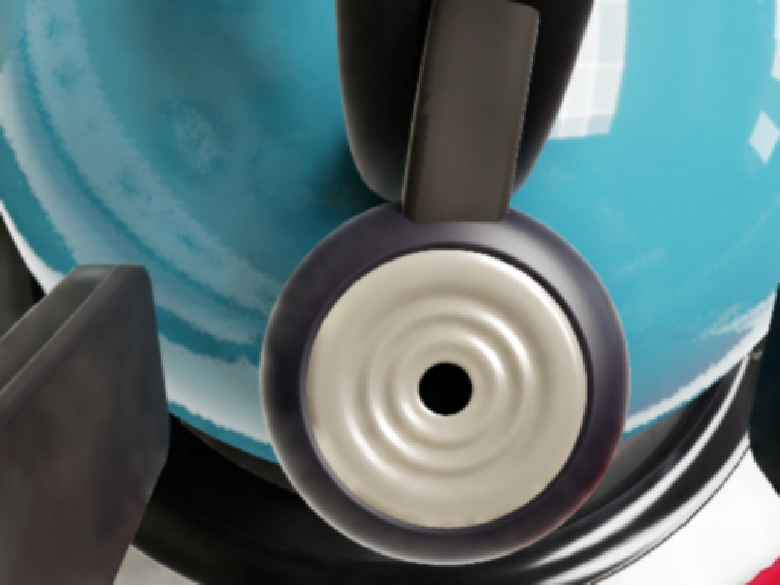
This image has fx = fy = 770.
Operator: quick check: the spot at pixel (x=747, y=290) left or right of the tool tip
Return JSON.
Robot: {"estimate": "right"}
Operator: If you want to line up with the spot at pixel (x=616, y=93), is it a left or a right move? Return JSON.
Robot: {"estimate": "right"}
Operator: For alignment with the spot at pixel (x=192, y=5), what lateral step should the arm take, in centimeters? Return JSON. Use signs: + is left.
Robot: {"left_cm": 4}
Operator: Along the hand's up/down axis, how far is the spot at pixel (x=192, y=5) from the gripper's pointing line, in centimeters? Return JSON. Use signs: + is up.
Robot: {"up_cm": 3}
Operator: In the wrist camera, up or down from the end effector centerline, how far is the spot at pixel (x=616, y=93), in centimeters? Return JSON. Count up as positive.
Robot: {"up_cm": 2}
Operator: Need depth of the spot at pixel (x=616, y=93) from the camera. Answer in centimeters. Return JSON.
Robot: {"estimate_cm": 12}
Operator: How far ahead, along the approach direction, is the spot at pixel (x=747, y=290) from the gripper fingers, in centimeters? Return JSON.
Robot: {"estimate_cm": 5}
